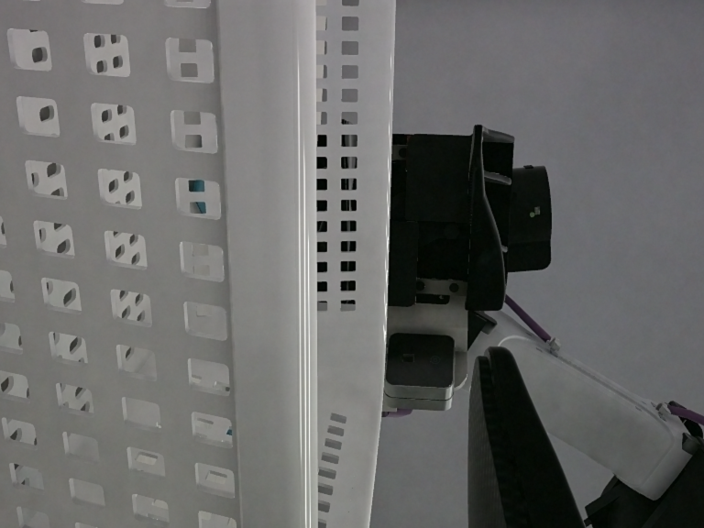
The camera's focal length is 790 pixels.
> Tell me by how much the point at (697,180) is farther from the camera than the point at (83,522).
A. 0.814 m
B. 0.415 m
A
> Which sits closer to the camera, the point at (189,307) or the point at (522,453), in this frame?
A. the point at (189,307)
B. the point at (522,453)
B
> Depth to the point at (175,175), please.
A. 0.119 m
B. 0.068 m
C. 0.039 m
A
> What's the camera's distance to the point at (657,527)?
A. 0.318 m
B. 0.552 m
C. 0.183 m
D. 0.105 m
B
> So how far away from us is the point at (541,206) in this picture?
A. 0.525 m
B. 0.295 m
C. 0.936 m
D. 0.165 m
A
